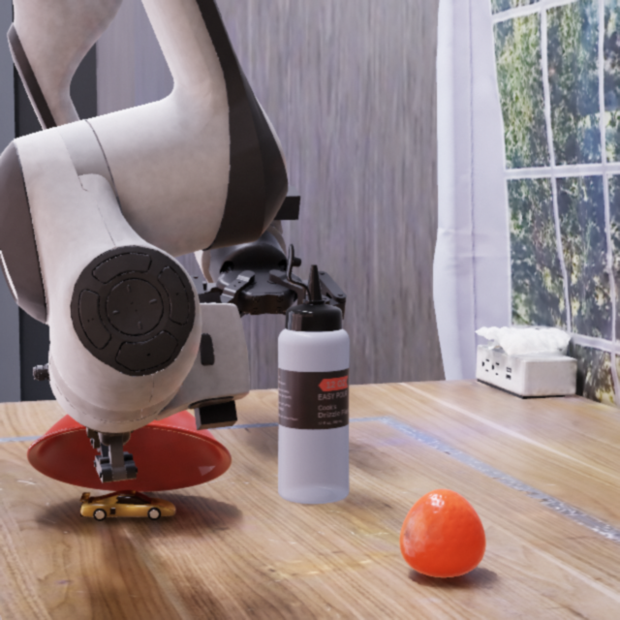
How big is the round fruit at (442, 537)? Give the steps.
Real size ≈ 6.0 cm
Endpoints: (411, 506), (473, 568)
Apparent size = √((473 - 411)² + (568 - 506)²) = 88 px
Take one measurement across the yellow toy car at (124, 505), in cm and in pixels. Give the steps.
Real size ≈ 7.5 cm
Endpoints: (80, 506), (173, 504)
Apparent size = √((173 - 80)² + (506 - 504)²) = 93 px
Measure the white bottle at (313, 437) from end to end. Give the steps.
Real size ≈ 14.3 cm
Endpoints: (313, 332), (313, 503)
Apparent size = 503 - 332 = 171 px
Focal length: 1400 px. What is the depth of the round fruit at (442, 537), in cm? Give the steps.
Depth = focal length · real size / apparent size = 1400 · 6.0 / 88 = 95.5 cm
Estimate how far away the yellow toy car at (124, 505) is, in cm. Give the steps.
Depth = focal length · real size / apparent size = 1400 · 7.5 / 93 = 112.9 cm
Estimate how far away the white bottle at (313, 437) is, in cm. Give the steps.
Depth = focal length · real size / apparent size = 1400 · 14.3 / 171 = 117.1 cm
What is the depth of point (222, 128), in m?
0.833
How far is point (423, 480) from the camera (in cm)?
125.4
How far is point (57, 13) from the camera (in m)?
1.261
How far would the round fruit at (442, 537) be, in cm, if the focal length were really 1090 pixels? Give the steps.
Depth = focal length · real size / apparent size = 1090 · 6.0 / 88 = 74.3 cm
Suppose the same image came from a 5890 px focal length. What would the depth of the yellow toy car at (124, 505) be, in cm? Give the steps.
Depth = focal length · real size / apparent size = 5890 · 7.5 / 93 = 475.0 cm
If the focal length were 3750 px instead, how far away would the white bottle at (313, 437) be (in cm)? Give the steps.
Depth = focal length · real size / apparent size = 3750 · 14.3 / 171 = 313.6 cm
